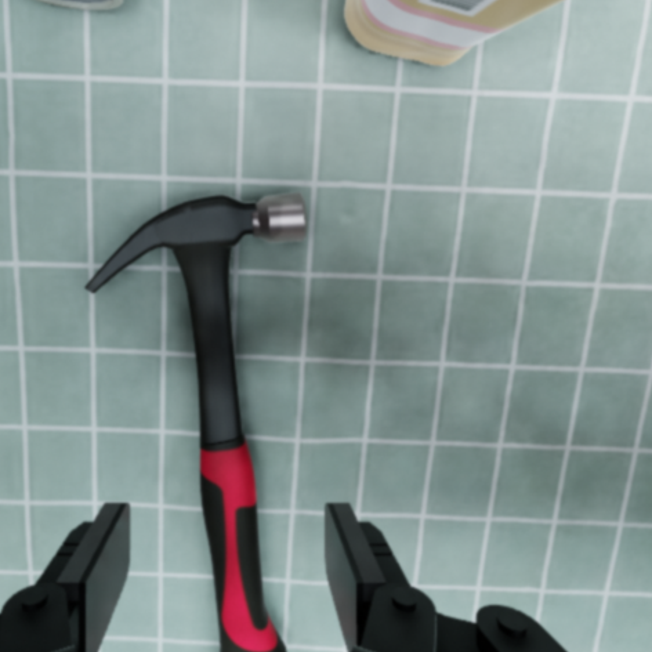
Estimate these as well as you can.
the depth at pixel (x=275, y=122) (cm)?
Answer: Approximately 21.0 centimeters
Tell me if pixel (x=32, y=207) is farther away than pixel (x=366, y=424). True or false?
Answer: False
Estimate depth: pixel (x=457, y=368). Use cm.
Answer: Approximately 27.3 centimeters
